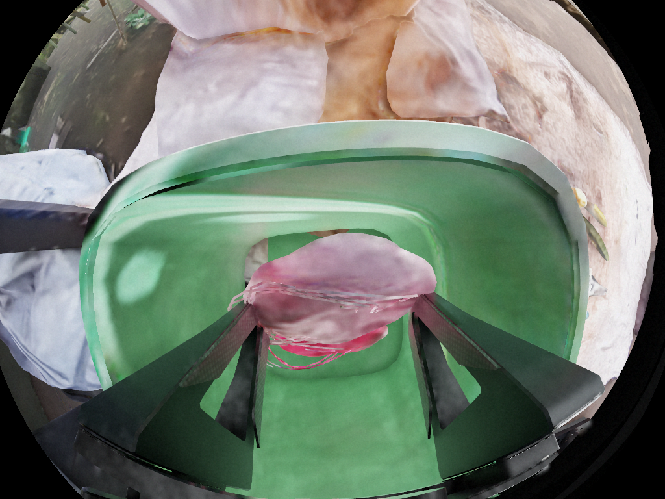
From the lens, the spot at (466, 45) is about 10.3 centimeters away.
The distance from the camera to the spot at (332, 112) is 14.7 centimeters.
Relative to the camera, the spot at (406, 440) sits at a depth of 11.3 centimeters.
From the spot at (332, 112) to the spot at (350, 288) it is 12.8 centimeters.
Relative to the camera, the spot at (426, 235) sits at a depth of 12.4 centimeters.
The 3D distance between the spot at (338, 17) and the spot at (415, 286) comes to 15.6 centimeters.
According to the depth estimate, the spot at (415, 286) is 7.8 centimeters from the camera.
